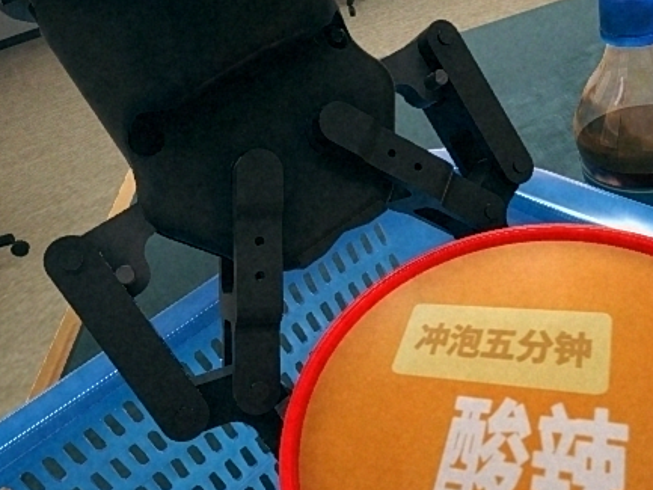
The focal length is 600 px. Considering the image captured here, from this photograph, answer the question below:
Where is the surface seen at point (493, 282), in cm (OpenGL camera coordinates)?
(4.7, -1.1, -16.7)

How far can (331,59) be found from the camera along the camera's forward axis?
174 millimetres

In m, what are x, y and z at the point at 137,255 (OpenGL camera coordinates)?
(-0.049, -0.002, -0.163)

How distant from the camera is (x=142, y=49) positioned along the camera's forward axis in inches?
5.56

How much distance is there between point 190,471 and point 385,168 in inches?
6.19

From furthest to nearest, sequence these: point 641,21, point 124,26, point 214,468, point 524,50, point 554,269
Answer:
point 524,50
point 214,468
point 641,21
point 554,269
point 124,26

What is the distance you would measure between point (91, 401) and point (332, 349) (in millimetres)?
109

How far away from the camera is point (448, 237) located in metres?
0.28

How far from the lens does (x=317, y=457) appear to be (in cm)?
14.5

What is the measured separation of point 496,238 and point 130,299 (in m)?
0.10

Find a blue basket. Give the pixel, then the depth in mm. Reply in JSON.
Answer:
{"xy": [8, 447], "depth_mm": 220}

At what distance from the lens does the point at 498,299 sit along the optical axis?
16.2cm

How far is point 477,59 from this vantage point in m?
0.58

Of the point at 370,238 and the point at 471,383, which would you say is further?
the point at 370,238

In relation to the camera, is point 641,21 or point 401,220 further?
point 401,220

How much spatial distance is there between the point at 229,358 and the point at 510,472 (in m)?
0.09

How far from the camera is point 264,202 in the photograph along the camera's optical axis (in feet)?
0.52

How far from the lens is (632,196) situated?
0.25 metres
